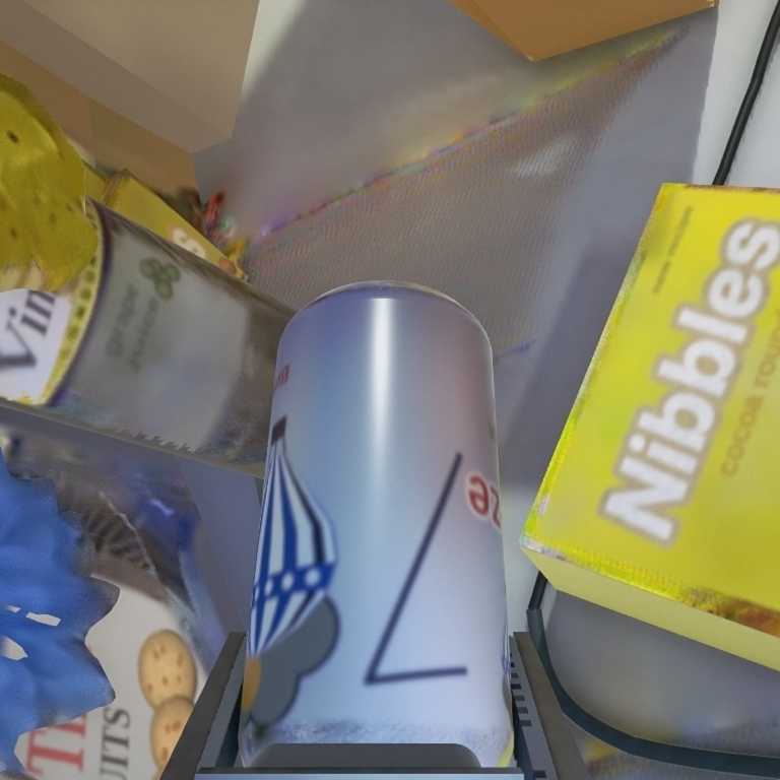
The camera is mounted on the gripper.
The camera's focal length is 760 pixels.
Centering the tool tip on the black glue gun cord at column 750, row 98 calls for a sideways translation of 13.5 cm right.
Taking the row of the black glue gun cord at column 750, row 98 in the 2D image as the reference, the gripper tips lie below it.
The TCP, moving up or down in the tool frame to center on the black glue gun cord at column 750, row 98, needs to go 14.6 cm up.
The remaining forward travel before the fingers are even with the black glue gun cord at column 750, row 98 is 13.3 cm.
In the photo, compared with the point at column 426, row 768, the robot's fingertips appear higher.
